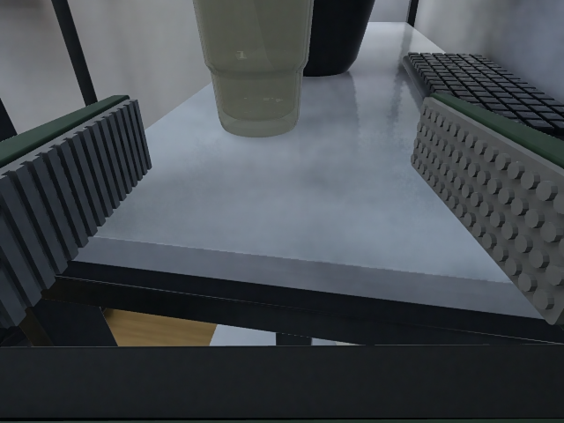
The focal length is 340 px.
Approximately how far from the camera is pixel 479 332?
14.1cm

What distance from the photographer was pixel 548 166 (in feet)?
0.177

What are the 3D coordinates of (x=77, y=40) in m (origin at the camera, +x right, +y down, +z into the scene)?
(-0.609, -0.509, 0.997)

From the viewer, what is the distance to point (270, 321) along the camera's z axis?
160 millimetres

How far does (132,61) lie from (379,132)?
1.224 meters

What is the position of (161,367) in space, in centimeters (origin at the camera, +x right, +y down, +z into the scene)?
(-0.8, 1.1, 2.3)

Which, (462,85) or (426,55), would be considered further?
(426,55)

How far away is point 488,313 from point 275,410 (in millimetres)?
162

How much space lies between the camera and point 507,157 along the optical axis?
62mm

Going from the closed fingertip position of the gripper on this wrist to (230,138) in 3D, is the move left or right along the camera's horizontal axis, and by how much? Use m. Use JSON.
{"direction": "left", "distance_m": 0.040}

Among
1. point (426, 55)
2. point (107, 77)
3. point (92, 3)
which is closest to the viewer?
point (426, 55)

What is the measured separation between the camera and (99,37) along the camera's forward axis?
1.187 meters

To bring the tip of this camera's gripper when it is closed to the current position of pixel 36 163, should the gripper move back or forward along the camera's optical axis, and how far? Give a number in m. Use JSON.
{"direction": "back", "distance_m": 0.058}

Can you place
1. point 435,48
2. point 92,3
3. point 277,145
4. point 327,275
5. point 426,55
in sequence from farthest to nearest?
1. point 92,3
2. point 435,48
3. point 426,55
4. point 277,145
5. point 327,275

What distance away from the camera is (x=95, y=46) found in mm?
1207

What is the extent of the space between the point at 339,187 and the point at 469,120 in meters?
0.125

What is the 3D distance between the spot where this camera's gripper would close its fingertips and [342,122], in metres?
0.192

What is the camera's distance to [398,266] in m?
0.146

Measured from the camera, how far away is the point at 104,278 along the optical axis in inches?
6.65

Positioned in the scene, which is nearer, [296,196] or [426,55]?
[296,196]

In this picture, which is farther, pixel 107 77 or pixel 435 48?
pixel 107 77

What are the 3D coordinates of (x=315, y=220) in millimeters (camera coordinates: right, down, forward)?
(18, 5, 174)

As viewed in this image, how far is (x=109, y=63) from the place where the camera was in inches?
48.61

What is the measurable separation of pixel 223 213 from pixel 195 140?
4.24 inches

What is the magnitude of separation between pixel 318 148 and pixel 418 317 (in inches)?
5.58

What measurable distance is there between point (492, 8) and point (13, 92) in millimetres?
1671

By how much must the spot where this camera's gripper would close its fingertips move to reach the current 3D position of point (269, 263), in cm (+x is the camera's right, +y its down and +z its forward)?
(-0.5, 5.5, 3.8)
